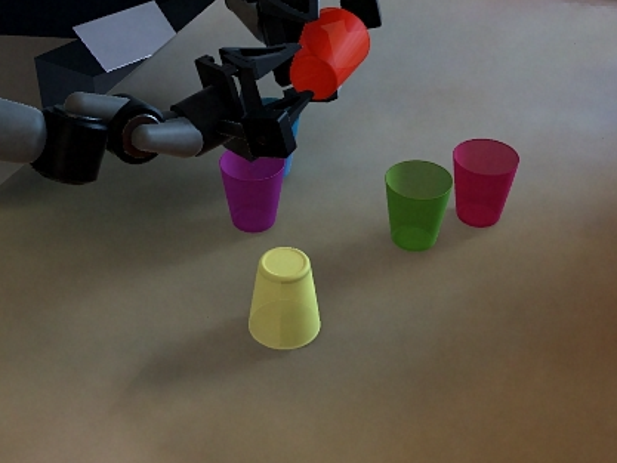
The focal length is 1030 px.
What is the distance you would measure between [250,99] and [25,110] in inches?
8.51

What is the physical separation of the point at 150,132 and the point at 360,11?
1.149 feet

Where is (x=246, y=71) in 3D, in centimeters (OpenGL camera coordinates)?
(-6.0, 15.3, -97.8)

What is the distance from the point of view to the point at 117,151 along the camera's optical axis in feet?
3.082

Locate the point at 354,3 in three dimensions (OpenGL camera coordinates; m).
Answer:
(0.052, 0.260, -1.163)

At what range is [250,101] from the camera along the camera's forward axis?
0.994 meters

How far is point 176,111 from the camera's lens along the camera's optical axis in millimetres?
993

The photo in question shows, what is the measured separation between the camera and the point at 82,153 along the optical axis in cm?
91.2

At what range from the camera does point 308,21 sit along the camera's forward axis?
3.455 feet

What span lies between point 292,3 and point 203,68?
0.155m

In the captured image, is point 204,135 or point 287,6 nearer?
point 204,135

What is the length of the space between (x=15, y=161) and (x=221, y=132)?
0.195 metres

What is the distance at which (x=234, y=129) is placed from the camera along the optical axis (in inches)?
37.98

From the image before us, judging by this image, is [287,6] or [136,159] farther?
[287,6]

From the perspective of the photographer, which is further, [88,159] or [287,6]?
[287,6]

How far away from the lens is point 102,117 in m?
0.931

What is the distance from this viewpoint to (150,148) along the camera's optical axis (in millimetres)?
939
